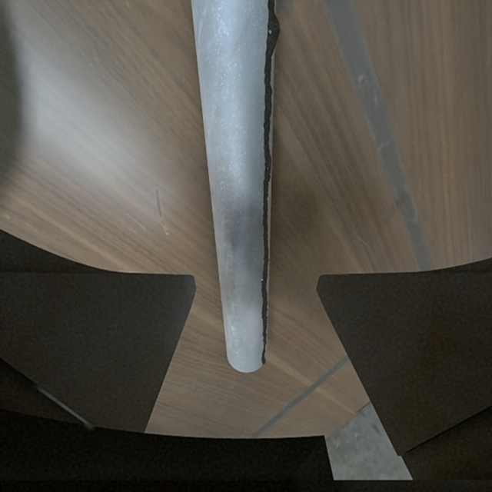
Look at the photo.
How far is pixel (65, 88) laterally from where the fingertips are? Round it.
Left 11 centimetres
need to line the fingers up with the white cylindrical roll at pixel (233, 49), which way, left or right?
Left
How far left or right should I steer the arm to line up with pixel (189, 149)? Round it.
Left 5 centimetres
